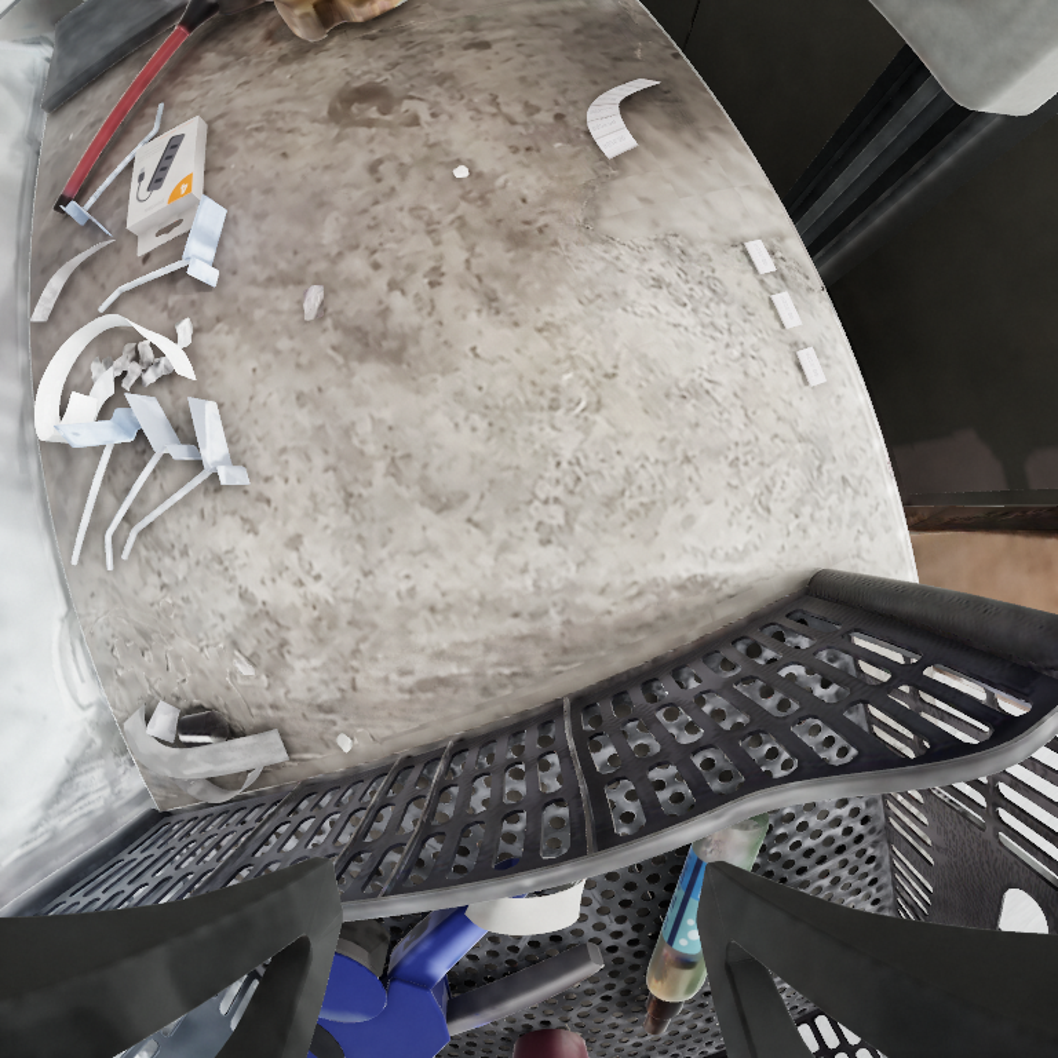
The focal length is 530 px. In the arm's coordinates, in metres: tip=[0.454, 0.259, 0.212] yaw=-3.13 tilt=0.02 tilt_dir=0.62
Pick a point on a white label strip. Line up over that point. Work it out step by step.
White label strip: at (605, 117)
Spot straight below the gripper: (532, 636)
Gap right in the image: about 0.045 m
Gap up in the image: about 0.304 m
Image right, in the arm's axes = (cos(yaw), sin(yaw)) = (cos(-3.13), sin(-3.13)) = (-1.000, -0.012)
Image up, in the arm's axes = (-sin(yaw), cos(yaw)) = (0.012, -1.000)
Move = gap right * image right + gap up * image up = 0.045 * (-1.000, -0.012) + 0.304 * (0.012, -1.000) = (-0.041, -0.305) m
Goal = tip + move = (0.454, 0.259) + (-0.041, -0.305) = (0.413, -0.046) m
Distance to move = sqrt((-0.041)^2 + (-0.305)^2) = 0.308 m
Lined up before moving (within 0.02 m)? 0.308 >= 0.02, so no
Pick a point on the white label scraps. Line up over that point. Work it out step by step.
White label scraps: at (134, 371)
Spot straight below the gripper: (532, 636)
Gap right in the image: about -0.252 m
Gap up in the image: about 0.156 m
Image right, in the arm's axes = (cos(yaw), sin(yaw)) = (cos(-3.13), sin(-3.13)) = (-1.000, -0.012)
Image up, in the arm's axes = (-sin(yaw), cos(yaw)) = (0.012, -1.000)
Move = gap right * image right + gap up * image up = -0.252 * (-1.000, -0.012) + 0.156 * (0.012, -1.000) = (0.254, -0.153) m
Goal = tip + move = (0.454, 0.259) + (0.254, -0.153) = (0.708, 0.106) m
Distance to move = sqrt(0.254^2 + (-0.153)^2) = 0.297 m
Lined up before moving (within 0.02 m)? 0.297 >= 0.02, so no
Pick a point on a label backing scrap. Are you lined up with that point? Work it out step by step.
Label backing scrap: at (196, 756)
Spot straight below the gripper: (532, 636)
Gap right in the image: about -0.197 m
Gap up in the image: about -0.079 m
Image right, in the arm's axes = (cos(yaw), sin(yaw)) = (cos(-3.13), sin(-3.13)) = (-1.000, -0.012)
Image up, in the arm's axes = (-sin(yaw), cos(yaw)) = (0.012, -1.000)
Move = gap right * image right + gap up * image up = -0.197 * (-1.000, -0.012) + (-0.079) * (0.012, -1.000) = (0.196, 0.081) m
Goal = tip + move = (0.454, 0.259) + (0.196, 0.081) = (0.650, 0.340) m
Distance to move = sqrt(0.196^2 + 0.081^2) = 0.212 m
Lined up (within 0.02 m)? 0.212 >= 0.02, so no
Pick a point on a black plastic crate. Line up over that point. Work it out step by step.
Black plastic crate: at (875, 768)
Spot straight below the gripper: (532, 636)
Gap right in the image: about 0.093 m
Gap up in the image: about -0.003 m
Image right, in the arm's axes = (cos(yaw), sin(yaw)) = (cos(-3.13), sin(-3.13)) = (-1.000, -0.012)
Image up, in the arm's axes = (-sin(yaw), cos(yaw)) = (0.012, -1.000)
Move = gap right * image right + gap up * image up = 0.093 * (-1.000, -0.012) + (-0.003) * (0.012, -1.000) = (-0.093, 0.002) m
Goal = tip + move = (0.454, 0.259) + (-0.093, 0.002) = (0.361, 0.261) m
Distance to move = sqrt((-0.093)^2 + 0.002^2) = 0.093 m
Lined up before moving (within 0.02 m)? 0.093 >= 0.02, so no
